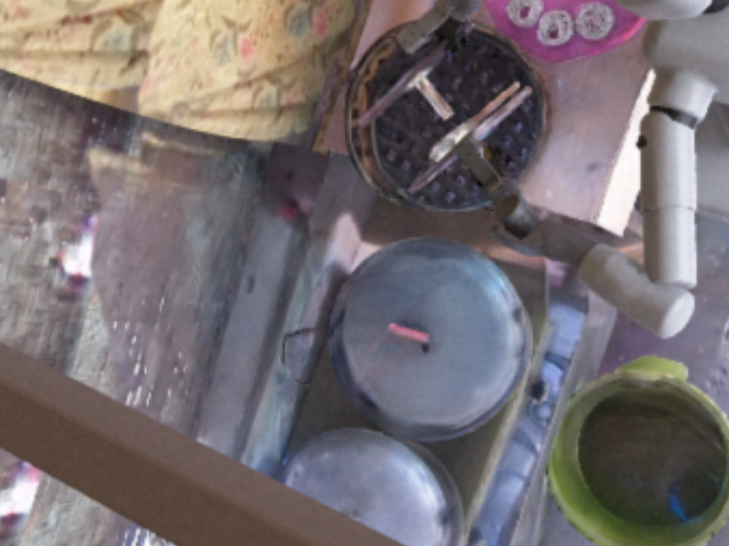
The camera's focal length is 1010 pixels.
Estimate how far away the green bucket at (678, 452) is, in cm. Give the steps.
Physical size ≈ 49.4 cm
Opposite edges: (579, 388), (707, 539)
Size in pixels = √((707 - 579)² + (539 - 388)²) = 198 px
Distance = focal length × physical size / size in pixels = 1010 × 49.4 / 198 = 252.0 cm
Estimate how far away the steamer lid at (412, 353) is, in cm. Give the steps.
Physical size ≈ 48.3 cm
Opposite edges: (357, 409), (498, 267)
Size in pixels = √((498 - 357)² + (409 - 267)²) = 200 px
Distance = focal length × physical size / size in pixels = 1010 × 48.3 / 200 = 243.9 cm
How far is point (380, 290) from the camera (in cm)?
237.6
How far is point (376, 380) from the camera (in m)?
2.373
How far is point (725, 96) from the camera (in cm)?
172.8
